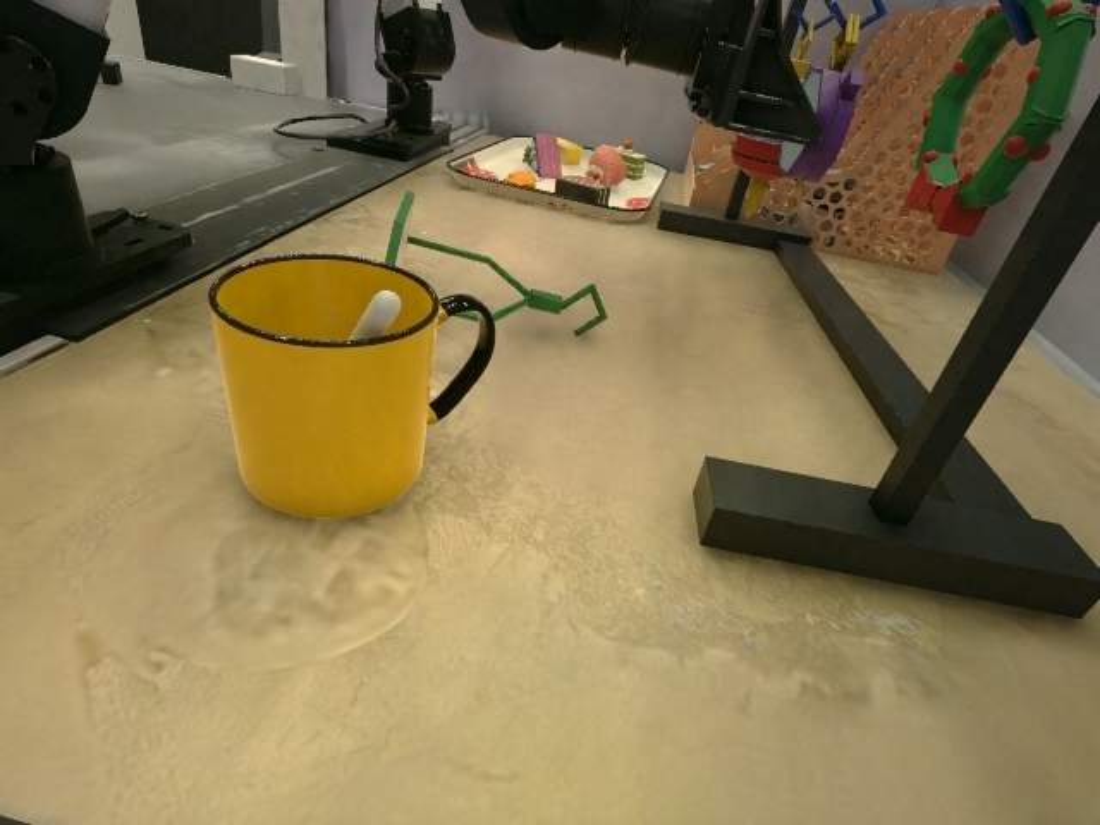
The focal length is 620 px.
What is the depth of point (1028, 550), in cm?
28.7
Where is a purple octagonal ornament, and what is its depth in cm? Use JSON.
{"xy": [829, 93], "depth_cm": 46.5}
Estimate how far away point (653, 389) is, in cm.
41.6
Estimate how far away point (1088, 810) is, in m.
0.213
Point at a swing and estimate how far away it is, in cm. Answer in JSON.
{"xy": [403, 220], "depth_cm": 37.7}
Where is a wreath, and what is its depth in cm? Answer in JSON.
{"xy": [1054, 88], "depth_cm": 23.2}
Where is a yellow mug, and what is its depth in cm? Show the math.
Position in the image: (291, 313)
Endpoints: (227, 401), (493, 353)
Size in pixels = √((493 - 227)² + (401 - 353)²) = 270 px
Physical size ≈ 12.1 cm
Distance from the camera = focal length × physical size / size in pixels = 620 × 12.1 / 270 = 27.8 cm
